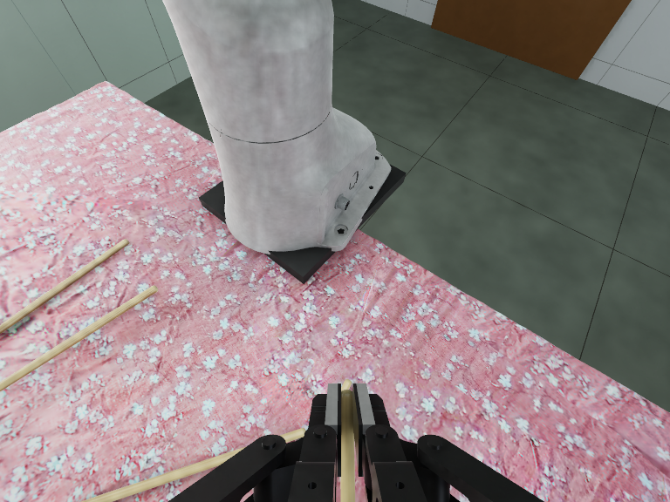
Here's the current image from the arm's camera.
depth of the wooden chopstick at (27, 370) 11.4 inches
depth of the spot at (266, 227) 13.4 inches
depth of the spot at (192, 491) 3.8 inches
depth of the spot at (292, 248) 14.3 inches
depth of the spot at (321, 234) 13.9 inches
depth of the spot at (385, 432) 4.8 inches
From the spot at (292, 248), how far is the wooden chopstick at (27, 370)? 10.1 inches
Need depth of the spot at (304, 72) from the camera. 8.9 inches
